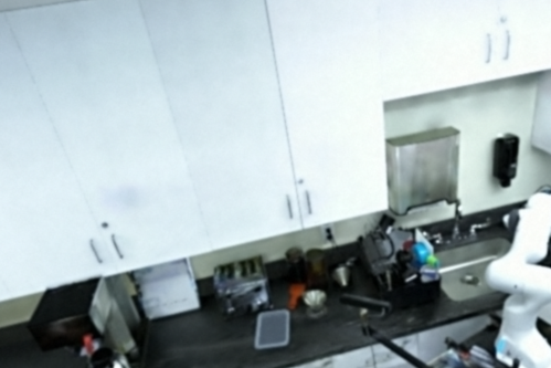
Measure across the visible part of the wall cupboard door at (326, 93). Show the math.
Actual size ~ 39.6 cm
Edges: (281, 101), (381, 84)
Size in pixels = sqrt((381 - 281)**2 + (101 - 84)**2) = 101 px
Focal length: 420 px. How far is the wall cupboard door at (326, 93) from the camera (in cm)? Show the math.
Distance from the camera = focal length * actual size / size in pixels = 420 * 39.6 / 101 = 164.7 cm
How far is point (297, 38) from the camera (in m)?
1.483
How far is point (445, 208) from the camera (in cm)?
237.3
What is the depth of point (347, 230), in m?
2.289
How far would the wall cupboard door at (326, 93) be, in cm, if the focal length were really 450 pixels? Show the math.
Distance from the camera = focal length * actual size / size in pixels = 450 * 39.6 / 101 = 176.4 cm
